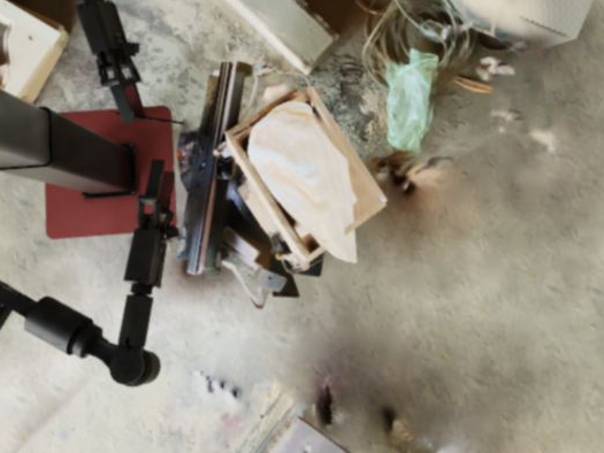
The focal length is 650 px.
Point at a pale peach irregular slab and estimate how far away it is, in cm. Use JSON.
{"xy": [291, 173], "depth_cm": 111.8}
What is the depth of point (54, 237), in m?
2.376
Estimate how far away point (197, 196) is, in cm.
142.8
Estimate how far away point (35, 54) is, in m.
2.394
